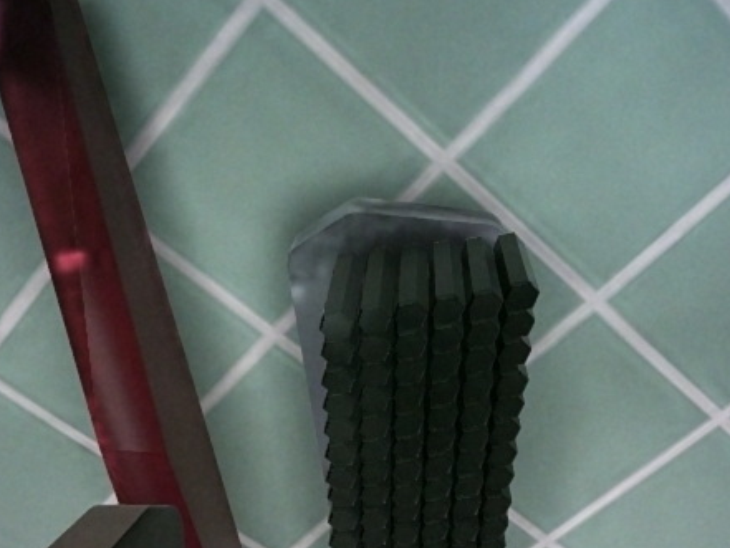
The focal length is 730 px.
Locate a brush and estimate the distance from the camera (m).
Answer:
(373,346), 0.104 m

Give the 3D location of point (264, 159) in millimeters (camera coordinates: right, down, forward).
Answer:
(-17, -19, 126)

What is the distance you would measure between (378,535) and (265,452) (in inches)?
1.66

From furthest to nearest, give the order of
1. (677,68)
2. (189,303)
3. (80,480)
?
(80,480), (189,303), (677,68)

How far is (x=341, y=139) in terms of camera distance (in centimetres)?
12.3

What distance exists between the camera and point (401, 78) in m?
0.119

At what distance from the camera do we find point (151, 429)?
0.421ft

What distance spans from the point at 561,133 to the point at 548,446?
6.5cm

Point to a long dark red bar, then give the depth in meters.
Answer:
[138,446], 0.129 meters

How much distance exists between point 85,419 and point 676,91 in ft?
0.417

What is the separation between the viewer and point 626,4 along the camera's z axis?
4.41 inches

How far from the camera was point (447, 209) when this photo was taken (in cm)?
12.6

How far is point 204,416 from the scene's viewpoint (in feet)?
0.493

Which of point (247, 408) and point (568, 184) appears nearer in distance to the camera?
point (568, 184)

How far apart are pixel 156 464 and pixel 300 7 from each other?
81mm

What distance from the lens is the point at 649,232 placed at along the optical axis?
127 millimetres

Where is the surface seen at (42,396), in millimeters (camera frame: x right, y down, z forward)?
(-64, 25, 150)

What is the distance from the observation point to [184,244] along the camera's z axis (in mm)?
134
